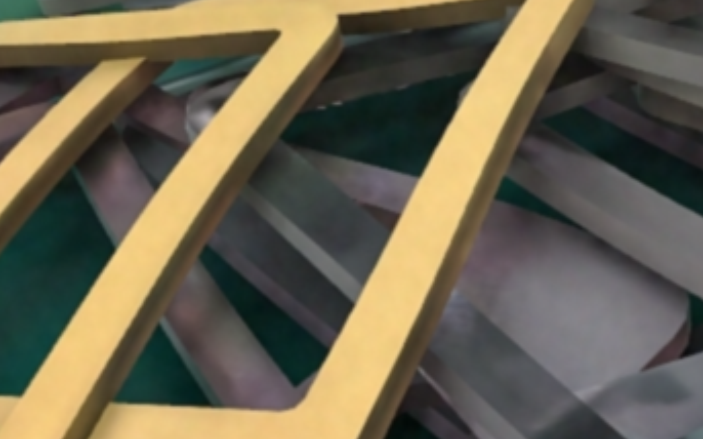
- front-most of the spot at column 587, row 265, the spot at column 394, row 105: the spot at column 587, row 265
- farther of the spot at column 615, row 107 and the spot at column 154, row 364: the spot at column 615, row 107
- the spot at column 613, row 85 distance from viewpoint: 29 cm
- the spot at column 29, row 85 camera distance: 33 cm
